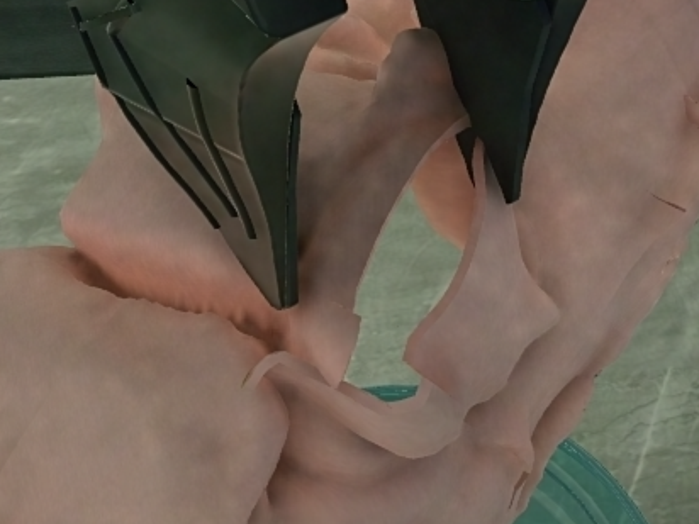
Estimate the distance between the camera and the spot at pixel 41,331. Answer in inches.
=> 14.7 inches
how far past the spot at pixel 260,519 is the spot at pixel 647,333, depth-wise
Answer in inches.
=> 10.0 inches
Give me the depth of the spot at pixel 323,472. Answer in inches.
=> 14.4 inches
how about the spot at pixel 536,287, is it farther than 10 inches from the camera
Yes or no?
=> yes
